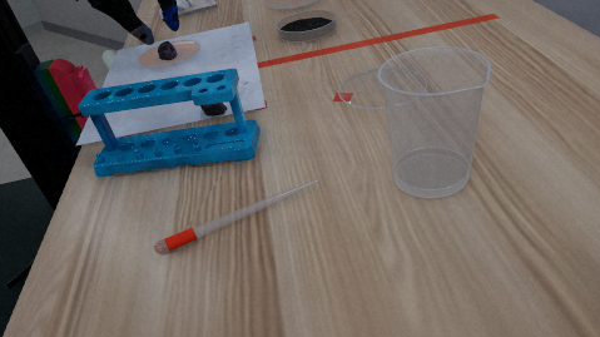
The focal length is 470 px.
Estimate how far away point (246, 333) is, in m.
0.304
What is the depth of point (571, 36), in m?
0.550
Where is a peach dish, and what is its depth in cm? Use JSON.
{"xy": [187, 49], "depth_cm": 70.2}
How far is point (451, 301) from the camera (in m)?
0.299
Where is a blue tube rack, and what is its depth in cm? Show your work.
Pixel: (218, 145)
Edge pixels: (100, 135), (244, 113)
Span in the image = √((244 − 100)² + (135 − 113)²) = 146 px
Real span ≈ 14.7 cm
Depth = focal length × real span / span in the image = 470 × 14.7 / 146 = 47.3 cm
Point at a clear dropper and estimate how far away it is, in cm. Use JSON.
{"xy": [167, 242], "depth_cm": 36.8}
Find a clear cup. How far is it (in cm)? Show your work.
Pixel: (449, 88)
Edge pixels: (434, 46), (434, 197)
Span in the image = 197 − 46 = 151 px
Real span ≈ 11.5 cm
Depth = focal length × real span / span in the image = 470 × 11.5 / 151 = 35.8 cm
